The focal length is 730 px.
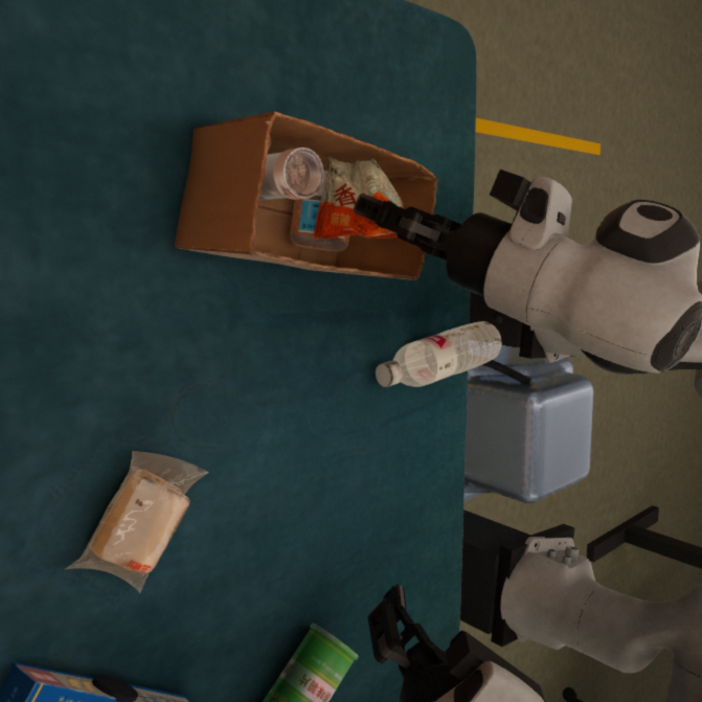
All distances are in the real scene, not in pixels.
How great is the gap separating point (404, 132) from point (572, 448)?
67.7cm

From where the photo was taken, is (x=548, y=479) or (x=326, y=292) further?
(x=548, y=479)

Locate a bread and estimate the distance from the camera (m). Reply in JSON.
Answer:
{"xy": [165, 484], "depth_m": 0.763}

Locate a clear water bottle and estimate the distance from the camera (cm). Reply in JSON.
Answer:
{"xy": [481, 348], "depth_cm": 104.5}

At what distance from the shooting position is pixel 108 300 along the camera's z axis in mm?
742

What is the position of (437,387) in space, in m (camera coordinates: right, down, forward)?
(0.132, 0.054, 1.093)

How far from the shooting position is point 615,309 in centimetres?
58.8

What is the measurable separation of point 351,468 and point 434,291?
0.28 meters

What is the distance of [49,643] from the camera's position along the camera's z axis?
0.76 m

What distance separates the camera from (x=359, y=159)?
0.81 metres

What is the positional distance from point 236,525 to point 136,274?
1.057ft

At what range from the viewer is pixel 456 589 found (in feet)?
3.92

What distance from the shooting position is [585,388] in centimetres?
132.9

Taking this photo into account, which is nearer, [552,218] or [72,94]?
[552,218]

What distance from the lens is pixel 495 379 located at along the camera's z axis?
52.17 inches

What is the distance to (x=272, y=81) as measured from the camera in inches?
32.56

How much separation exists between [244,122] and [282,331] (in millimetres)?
273

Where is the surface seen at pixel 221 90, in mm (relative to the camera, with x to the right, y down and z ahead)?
(-139, -281, 787)

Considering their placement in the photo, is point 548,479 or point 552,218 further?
point 548,479
